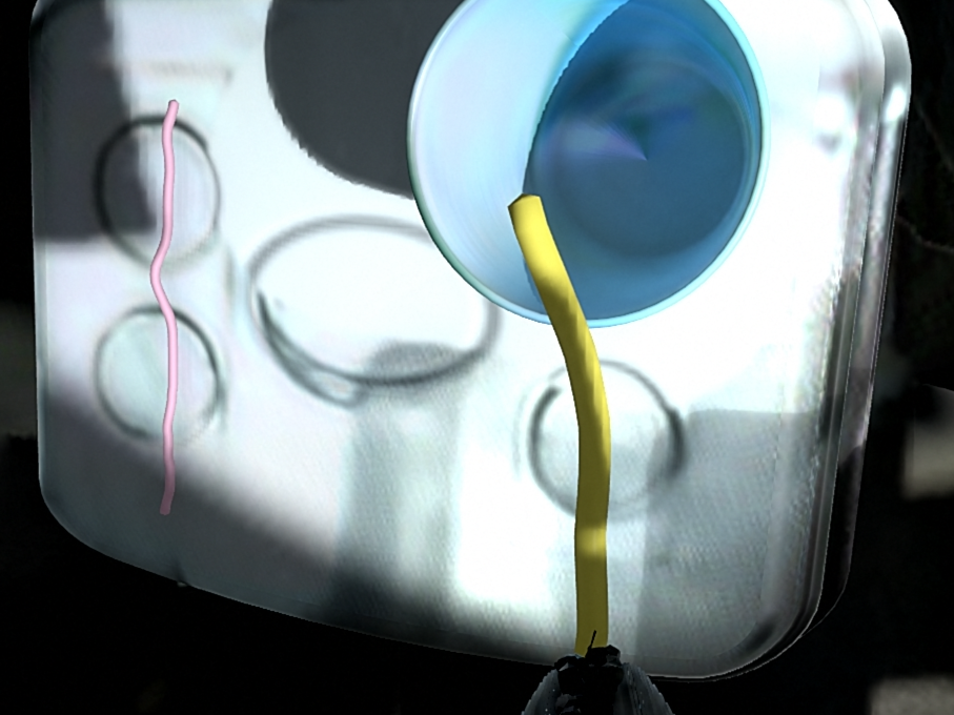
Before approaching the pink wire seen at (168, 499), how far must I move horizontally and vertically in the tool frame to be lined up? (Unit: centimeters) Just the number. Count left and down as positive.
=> (12.9, 11.8)
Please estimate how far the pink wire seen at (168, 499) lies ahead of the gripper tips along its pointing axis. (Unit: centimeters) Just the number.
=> 21.9
